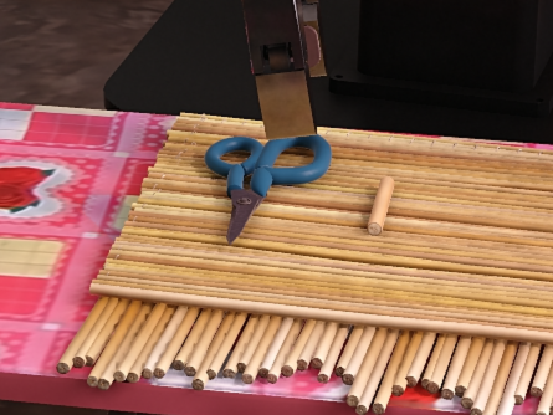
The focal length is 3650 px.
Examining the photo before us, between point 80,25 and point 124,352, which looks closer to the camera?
point 124,352

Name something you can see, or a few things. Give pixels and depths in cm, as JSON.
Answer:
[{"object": "blue handled scissors", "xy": [260, 162], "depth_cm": 252.6}, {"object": "loose bamboo stick", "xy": [377, 215], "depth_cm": 245.2}]

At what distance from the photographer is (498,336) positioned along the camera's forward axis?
230.9 cm

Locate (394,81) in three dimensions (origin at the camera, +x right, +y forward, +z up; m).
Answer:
(0.093, 2.875, 0.099)

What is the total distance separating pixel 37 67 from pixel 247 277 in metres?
1.278

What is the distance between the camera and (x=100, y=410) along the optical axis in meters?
2.916

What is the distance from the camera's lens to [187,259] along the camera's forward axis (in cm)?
240.0

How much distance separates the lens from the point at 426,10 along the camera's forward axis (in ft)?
9.357

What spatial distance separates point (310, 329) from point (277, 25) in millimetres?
208

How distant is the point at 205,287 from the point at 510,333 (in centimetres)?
20.1

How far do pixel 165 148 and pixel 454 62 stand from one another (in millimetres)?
365

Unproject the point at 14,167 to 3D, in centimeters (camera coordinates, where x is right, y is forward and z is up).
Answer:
(-18.5, 257.4, 2.8)

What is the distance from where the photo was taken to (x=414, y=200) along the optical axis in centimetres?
250.4

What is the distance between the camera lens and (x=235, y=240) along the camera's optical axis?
242.8 centimetres

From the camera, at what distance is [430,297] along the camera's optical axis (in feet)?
7.733

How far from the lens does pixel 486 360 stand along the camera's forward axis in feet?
7.506

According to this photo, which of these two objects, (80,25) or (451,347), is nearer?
(451,347)

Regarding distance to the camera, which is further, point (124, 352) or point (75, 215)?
point (75, 215)
